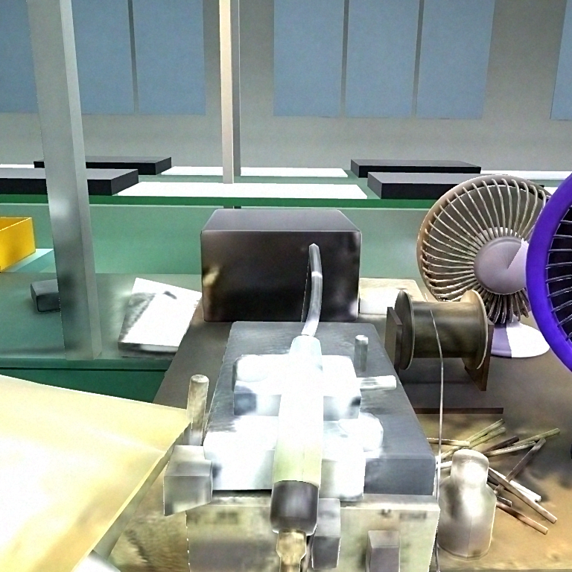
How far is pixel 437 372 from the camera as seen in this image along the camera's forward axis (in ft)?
1.540

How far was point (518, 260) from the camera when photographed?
1.591ft

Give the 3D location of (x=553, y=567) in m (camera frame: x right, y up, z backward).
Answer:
(0.130, -0.137, -0.275)

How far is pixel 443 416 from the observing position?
0.412 meters

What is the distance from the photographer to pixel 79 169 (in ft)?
2.079

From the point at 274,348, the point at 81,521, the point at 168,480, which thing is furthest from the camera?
the point at 274,348

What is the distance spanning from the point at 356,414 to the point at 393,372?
74 millimetres

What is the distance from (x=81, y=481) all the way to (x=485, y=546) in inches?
9.21

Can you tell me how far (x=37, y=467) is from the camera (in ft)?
0.395

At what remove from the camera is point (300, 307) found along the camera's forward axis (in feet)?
1.926

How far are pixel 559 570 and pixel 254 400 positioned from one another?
17.3 cm

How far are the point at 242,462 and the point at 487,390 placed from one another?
274 mm

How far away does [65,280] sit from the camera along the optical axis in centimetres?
66.1

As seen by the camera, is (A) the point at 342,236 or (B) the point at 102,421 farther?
(A) the point at 342,236

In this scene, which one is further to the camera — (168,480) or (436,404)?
(436,404)

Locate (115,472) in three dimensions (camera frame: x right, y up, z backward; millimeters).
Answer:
(-35, -38, -116)

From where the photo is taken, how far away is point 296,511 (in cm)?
19.9

